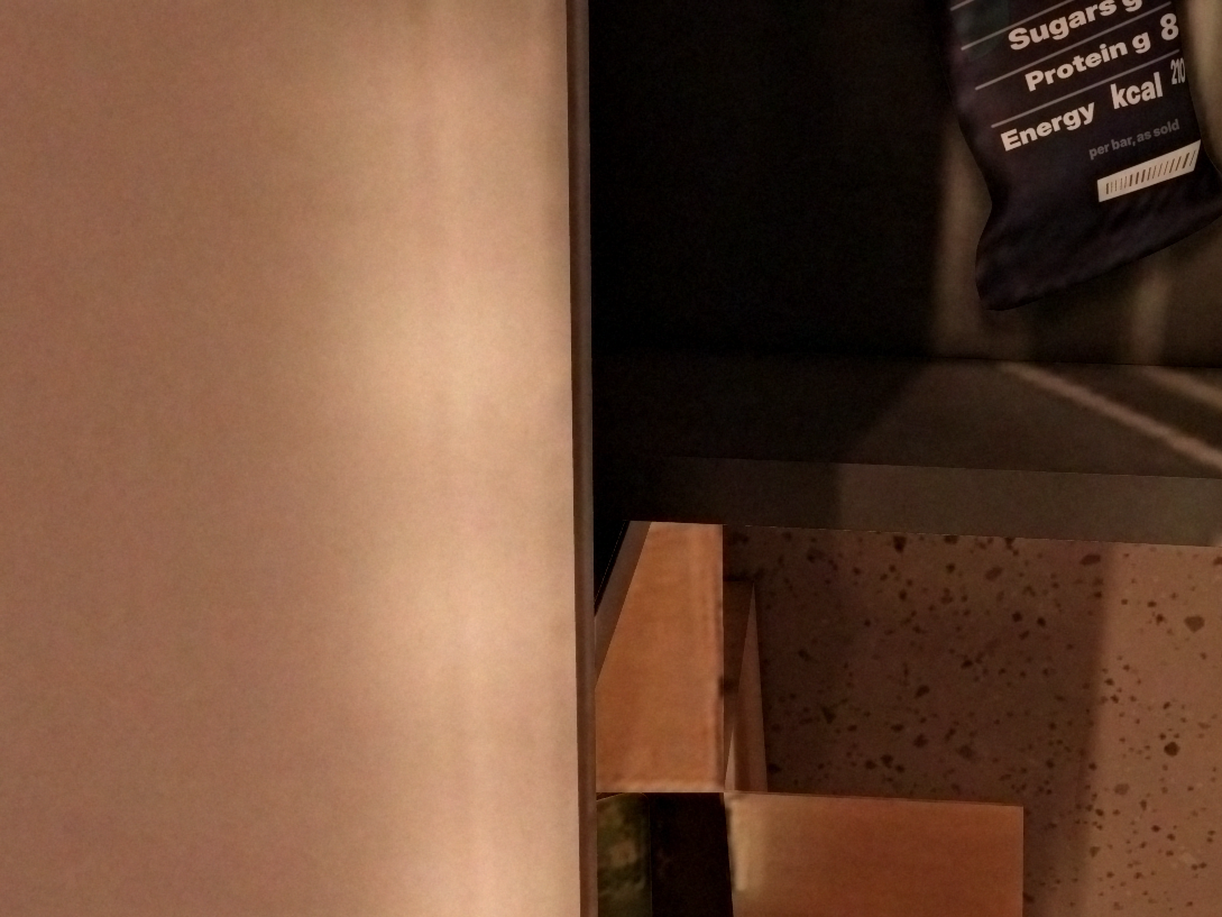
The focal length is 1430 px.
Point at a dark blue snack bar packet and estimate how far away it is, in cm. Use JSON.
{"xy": [1110, 131], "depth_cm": 36.5}
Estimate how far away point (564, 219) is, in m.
0.170
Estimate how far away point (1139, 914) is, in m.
1.210
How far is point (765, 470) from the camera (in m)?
0.320
